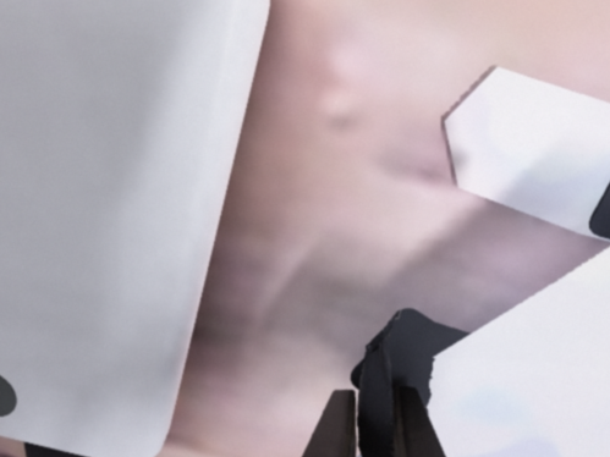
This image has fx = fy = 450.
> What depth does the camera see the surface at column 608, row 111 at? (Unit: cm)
8.8 centimetres
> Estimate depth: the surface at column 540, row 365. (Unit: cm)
10.2 centimetres
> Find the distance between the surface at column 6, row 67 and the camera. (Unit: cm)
8.3 centimetres
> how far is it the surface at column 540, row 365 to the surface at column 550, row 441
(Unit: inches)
1.5 inches
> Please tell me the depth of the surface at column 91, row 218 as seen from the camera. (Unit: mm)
98 millimetres
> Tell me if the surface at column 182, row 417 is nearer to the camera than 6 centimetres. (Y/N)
N
